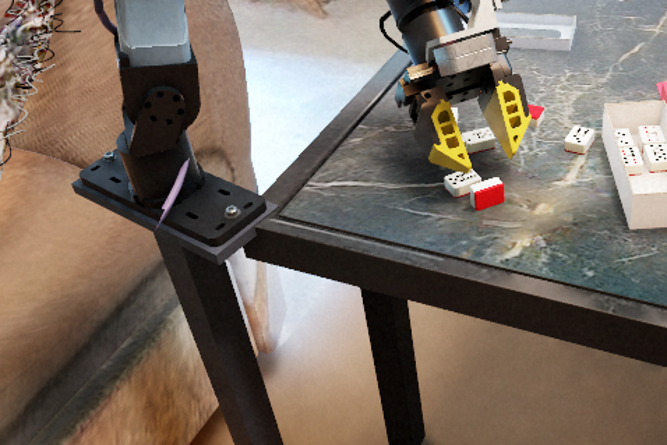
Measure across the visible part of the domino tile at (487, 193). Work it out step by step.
Actual size ≈ 3.1 cm
Endpoints: (470, 199), (503, 189)
Size in the image = √((503 - 470)² + (199 - 189)²) = 34 px
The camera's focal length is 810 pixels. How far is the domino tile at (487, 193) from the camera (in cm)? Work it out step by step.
Distance = focal length · actual size / size in the image = 810 · 3.1 / 34 = 73.9 cm
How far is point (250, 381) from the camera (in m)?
0.95
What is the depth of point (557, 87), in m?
0.89
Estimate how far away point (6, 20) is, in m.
1.04
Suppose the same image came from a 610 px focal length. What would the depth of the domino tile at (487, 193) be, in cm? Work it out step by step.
Distance = focal length · actual size / size in the image = 610 · 3.1 / 34 = 55.6 cm
